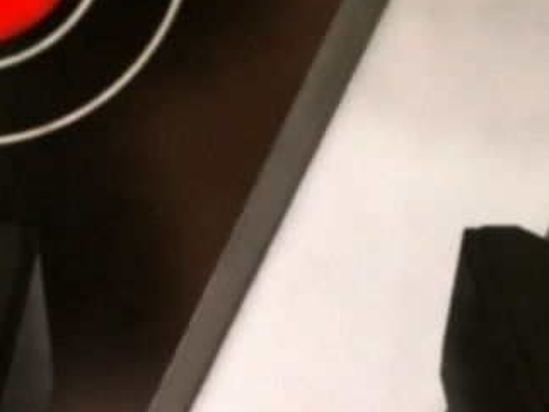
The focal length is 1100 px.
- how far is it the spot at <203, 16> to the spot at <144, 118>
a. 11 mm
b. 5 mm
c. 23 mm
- c
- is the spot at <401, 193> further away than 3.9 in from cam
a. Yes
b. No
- a
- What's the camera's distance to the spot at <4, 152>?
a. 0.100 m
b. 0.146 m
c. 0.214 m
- c
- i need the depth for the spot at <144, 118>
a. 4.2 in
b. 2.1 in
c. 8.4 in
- c
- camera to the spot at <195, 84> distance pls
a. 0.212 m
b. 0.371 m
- a
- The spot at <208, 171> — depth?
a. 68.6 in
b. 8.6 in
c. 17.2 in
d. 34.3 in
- b
